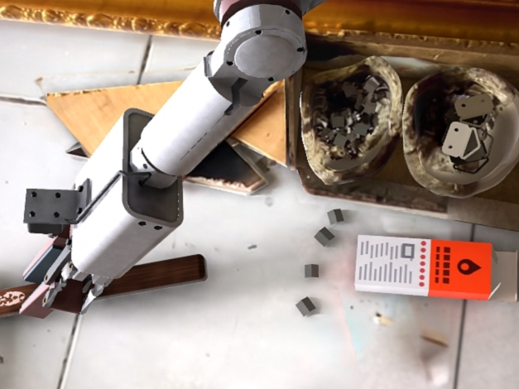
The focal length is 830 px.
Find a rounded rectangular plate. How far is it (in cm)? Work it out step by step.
Location: (473, 106)
Edge pixels: (459, 116), (492, 107)
Apparent size = sqrt((492 - 459)^2 + (116 - 107)^2) = 34 px
True size: about 2.6 cm
Distance from the camera = focal length * true size / apparent size = 830 * 2.6 / 34 = 63.5 cm
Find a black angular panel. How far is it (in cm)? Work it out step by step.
Location: (218, 173)
Edge pixels: (207, 158), (242, 195)
Apparent size = sqrt((242 - 207)^2 + (195 - 158)^2) = 51 px
True size: about 4.5 cm
Distance from the camera = focal length * true size / apparent size = 830 * 4.5 / 51 = 73.2 cm
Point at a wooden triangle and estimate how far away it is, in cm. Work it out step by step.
Location: (257, 131)
Edge pixels: (239, 127), (285, 126)
Apparent size = sqrt((285 - 239)^2 + (127 - 126)^2) = 46 px
True size: about 3.9 cm
Distance from the camera = focal length * true size / apparent size = 830 * 3.9 / 46 = 70.4 cm
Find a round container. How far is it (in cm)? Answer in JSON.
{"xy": [427, 124], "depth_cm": 66.1}
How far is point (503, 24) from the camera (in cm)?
65.2
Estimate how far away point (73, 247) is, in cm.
56.7
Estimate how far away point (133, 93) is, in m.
0.733
